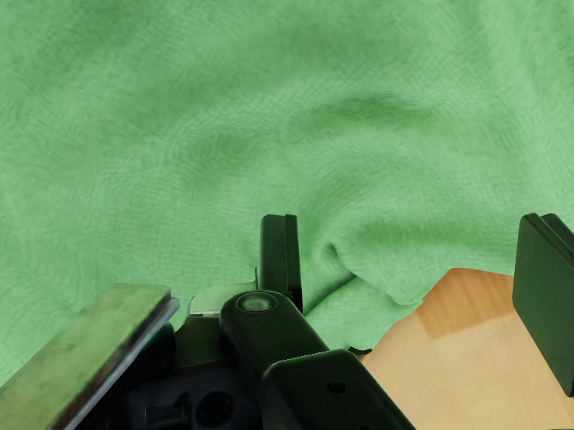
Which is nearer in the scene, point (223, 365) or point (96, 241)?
point (223, 365)

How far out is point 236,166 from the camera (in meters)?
0.232

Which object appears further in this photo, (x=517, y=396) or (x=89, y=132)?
(x=517, y=396)

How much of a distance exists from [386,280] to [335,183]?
0.115 ft

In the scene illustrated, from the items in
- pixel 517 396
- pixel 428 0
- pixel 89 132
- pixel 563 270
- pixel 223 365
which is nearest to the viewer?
pixel 223 365

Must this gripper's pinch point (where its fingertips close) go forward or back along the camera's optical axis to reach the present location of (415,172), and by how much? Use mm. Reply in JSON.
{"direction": "forward", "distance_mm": 61}

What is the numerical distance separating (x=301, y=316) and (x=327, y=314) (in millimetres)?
137

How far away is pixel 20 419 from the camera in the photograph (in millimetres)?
91

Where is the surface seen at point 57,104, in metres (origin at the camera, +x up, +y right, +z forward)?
(0.031, -0.064, 0.226)

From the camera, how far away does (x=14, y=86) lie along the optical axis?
0.741 feet

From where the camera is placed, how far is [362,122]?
0.225 meters

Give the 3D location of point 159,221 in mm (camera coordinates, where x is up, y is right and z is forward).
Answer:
(-2, -39, 246)

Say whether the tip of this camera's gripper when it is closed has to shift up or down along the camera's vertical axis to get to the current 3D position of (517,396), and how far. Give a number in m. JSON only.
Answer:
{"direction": "down", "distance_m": 0.055}

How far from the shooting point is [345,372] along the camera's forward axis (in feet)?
0.326

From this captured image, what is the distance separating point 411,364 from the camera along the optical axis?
0.275 metres

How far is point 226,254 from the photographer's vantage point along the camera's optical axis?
253 mm

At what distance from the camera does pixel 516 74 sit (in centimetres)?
21.4

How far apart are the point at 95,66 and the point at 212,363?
123 millimetres

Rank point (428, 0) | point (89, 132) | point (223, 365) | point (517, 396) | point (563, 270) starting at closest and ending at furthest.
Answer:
point (223, 365) → point (563, 270) → point (428, 0) → point (89, 132) → point (517, 396)

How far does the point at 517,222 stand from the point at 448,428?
88mm

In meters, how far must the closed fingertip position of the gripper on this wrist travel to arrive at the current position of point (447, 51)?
0.069

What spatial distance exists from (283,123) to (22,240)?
0.089 meters

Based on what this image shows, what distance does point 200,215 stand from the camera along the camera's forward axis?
245 mm

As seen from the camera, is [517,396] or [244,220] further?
[517,396]

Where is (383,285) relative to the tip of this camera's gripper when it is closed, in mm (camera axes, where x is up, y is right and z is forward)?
(-15, 4, 76)

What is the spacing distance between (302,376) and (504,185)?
149 millimetres

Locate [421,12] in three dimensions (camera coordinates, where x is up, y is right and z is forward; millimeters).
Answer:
(53, 35, 211)
